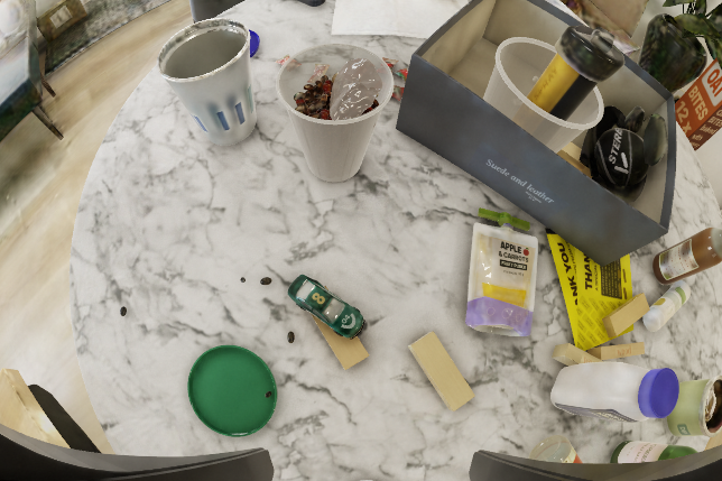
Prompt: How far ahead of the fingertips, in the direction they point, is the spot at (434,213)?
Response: 0.294 meters

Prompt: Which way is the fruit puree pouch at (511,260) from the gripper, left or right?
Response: right

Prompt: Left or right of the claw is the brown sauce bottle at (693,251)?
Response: right

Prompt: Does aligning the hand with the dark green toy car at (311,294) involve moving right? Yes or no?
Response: no

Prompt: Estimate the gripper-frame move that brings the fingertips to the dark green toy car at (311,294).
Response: 0.056 meters to the left, then 0.031 meters down, then 0.199 meters forward

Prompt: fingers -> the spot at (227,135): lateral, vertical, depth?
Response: 0.166 meters to the left, then 0.109 meters up, then 0.294 meters forward

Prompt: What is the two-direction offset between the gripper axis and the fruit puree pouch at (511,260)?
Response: 0.134 meters to the right, then 0.018 meters down

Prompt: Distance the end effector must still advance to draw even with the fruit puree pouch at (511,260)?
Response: 0.245 meters

